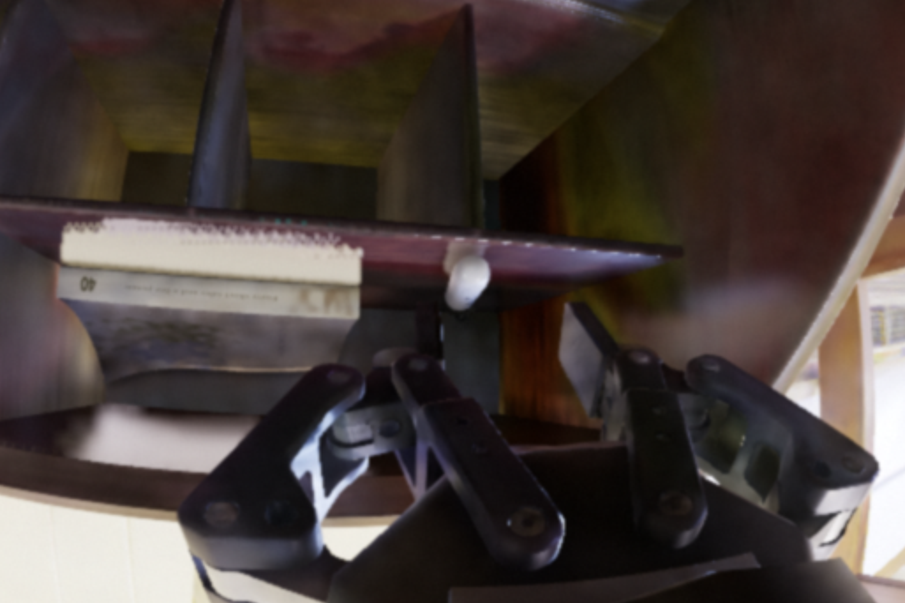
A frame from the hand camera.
Which is nearer to the fingers' tips: the spot at pixel 34,385 or the spot at pixel 706,57? Reply in plain English. The spot at pixel 706,57 is the closer one.
